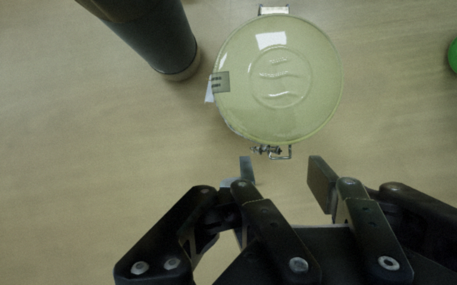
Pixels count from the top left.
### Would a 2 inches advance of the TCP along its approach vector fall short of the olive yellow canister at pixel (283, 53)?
no

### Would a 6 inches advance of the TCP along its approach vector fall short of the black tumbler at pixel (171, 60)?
no

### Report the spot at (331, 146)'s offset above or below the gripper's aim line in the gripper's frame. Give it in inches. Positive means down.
1.8

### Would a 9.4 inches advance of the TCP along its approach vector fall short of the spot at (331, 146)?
no

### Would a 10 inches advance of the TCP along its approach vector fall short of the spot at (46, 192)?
no

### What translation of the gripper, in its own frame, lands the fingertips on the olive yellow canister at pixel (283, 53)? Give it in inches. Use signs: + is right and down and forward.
[0.1, -2.9, 1.0]

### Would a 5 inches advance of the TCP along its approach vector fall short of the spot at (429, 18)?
yes

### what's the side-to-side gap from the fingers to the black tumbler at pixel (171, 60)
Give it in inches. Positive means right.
-3.7

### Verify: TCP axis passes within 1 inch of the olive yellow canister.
no

